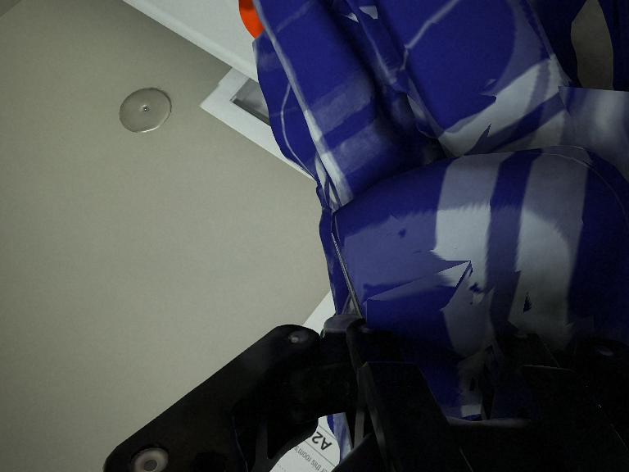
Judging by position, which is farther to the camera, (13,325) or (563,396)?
(13,325)

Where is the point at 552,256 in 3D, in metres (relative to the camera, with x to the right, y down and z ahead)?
(0.051, 0.004, 0.101)

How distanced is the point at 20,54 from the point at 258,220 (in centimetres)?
67.5

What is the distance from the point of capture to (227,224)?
818 millimetres

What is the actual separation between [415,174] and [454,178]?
0.011 meters

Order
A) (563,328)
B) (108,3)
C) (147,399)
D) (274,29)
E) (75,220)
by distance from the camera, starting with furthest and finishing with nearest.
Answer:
(108,3), (75,220), (147,399), (274,29), (563,328)

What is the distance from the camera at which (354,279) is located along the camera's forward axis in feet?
0.382

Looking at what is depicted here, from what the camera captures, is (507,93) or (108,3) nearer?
(507,93)

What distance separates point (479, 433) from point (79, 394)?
0.771 meters

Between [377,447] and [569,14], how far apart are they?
0.654 feet

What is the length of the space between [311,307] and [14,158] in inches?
25.57

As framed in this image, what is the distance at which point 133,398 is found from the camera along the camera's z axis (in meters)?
0.713

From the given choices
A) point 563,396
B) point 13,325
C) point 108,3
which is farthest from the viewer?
point 108,3

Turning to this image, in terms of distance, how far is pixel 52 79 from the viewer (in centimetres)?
97.6

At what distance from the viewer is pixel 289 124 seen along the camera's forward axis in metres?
0.210

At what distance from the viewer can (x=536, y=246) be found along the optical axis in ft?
0.318

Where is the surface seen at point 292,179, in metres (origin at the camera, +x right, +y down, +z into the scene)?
(-0.039, -0.101, 0.844)

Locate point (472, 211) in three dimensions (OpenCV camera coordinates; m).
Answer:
(0.032, -0.005, 0.097)

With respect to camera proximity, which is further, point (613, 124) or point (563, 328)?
point (613, 124)

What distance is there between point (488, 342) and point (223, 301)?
67.4 cm

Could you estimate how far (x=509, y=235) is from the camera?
0.096 meters

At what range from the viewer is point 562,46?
0.702ft

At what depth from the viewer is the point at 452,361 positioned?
13.0 centimetres
